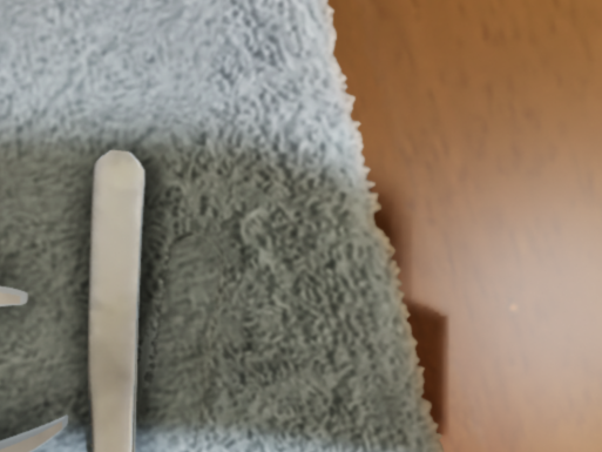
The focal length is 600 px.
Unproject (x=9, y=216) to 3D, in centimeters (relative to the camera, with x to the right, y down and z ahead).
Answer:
(-5.4, -0.2, 11.1)

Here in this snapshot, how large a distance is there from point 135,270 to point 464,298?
64mm

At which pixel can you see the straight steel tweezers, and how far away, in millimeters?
(122, 221), 106 millimeters

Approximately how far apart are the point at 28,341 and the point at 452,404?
0.084m

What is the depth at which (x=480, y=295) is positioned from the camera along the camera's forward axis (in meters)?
0.121

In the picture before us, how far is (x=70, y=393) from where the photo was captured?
11.3cm

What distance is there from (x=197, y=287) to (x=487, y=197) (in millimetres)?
59

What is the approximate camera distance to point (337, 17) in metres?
0.119

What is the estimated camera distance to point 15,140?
111mm

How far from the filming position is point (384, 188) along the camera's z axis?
4.74 inches

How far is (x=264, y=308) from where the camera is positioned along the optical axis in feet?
0.363

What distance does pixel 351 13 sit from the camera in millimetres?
119

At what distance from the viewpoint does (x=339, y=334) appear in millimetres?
108

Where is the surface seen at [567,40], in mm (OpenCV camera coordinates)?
(52, -36, 120)
